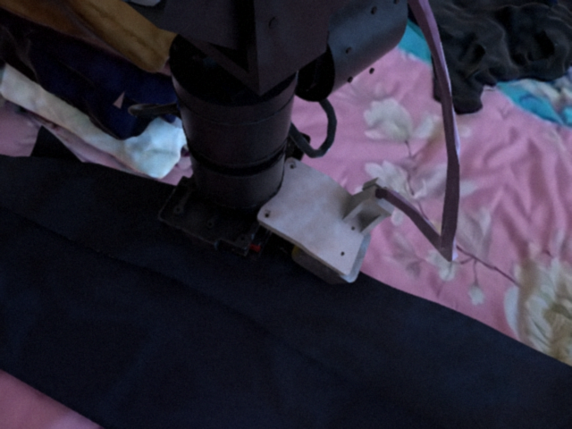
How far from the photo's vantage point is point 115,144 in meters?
0.439

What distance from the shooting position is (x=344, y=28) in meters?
0.194

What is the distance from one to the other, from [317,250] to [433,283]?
9.03 inches

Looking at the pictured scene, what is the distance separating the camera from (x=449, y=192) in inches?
4.78

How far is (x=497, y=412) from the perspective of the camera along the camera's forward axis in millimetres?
296

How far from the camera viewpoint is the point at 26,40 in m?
0.389

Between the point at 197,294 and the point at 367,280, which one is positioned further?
the point at 197,294

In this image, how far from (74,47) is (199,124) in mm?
278

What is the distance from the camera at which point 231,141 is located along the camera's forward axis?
0.618ft

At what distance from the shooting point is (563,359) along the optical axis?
0.394m

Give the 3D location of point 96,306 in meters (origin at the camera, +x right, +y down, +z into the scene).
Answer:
(-0.152, 0.073, 0.326)

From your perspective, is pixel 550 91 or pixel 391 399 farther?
pixel 550 91

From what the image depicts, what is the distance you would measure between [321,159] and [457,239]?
18.5 cm

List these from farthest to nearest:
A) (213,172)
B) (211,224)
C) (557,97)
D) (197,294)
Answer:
(557,97), (197,294), (211,224), (213,172)

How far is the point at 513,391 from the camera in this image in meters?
0.290

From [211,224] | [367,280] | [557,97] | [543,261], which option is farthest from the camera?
[557,97]

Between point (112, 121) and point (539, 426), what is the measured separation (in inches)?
17.23

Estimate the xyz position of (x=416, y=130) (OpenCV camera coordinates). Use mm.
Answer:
(183, -118, 571)

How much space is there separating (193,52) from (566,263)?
48.6cm

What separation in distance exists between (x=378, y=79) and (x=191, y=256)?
0.435m

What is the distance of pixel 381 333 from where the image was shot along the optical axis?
11.81 inches

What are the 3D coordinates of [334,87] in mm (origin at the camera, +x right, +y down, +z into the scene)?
(25, -65, 209)

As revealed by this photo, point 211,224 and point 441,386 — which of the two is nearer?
point 211,224
